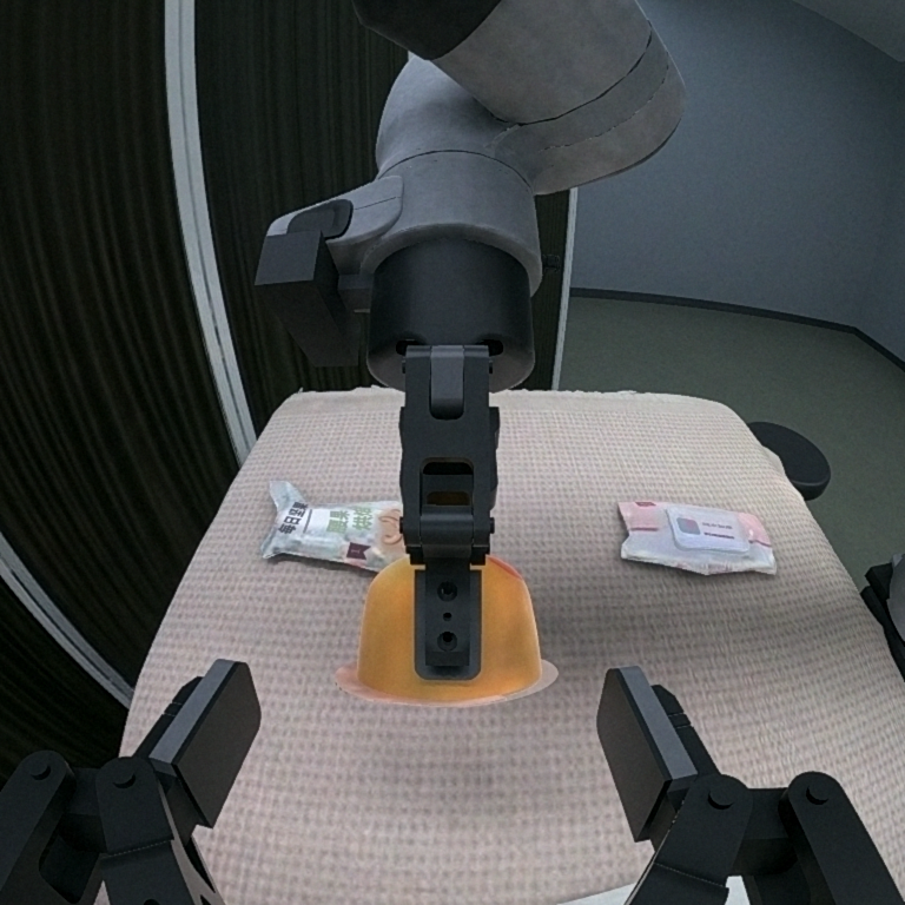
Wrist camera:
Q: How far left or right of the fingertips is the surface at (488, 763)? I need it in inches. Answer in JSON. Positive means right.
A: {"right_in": 1.2}
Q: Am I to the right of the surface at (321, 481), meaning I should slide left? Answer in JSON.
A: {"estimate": true}
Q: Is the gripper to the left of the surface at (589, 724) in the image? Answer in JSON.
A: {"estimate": true}
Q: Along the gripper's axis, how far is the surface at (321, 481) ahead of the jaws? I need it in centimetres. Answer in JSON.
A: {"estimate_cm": 41.3}
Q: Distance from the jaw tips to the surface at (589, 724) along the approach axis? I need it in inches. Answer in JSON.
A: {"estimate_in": 6.1}
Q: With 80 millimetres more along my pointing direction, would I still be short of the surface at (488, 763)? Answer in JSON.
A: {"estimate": true}
